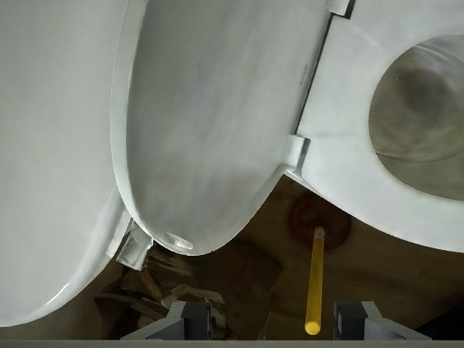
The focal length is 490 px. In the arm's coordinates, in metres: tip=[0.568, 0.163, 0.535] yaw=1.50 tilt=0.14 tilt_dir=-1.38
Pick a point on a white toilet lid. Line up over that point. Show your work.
White toilet lid: at (232, 137)
Spot straight below the gripper: (313, 146)
Offset right in the image ≈ -0.064 m
Offset up in the image ≈ 0.040 m
Image right, in the arm's axes = (cos(yaw), sin(yaw)) = (cos(1.50), sin(1.50)) = (0.071, 0.997)
Image up, in the arm's axes = (-sin(yaw), cos(yaw)) = (-0.997, 0.071)
Move = offset right · image right + offset up · image up = -0.064 · (0.071, 0.997) + 0.040 · (-0.997, 0.071) = (-0.044, -0.061) m
New position = tip + move = (0.568, 0.163) + (-0.044, -0.061) = (0.524, 0.102) m
Length of the move = √((-0.044)² + (-0.061)²) = 0.075 m
Already lined up (within 0.02 m)? 0.075 ≥ 0.02, so no
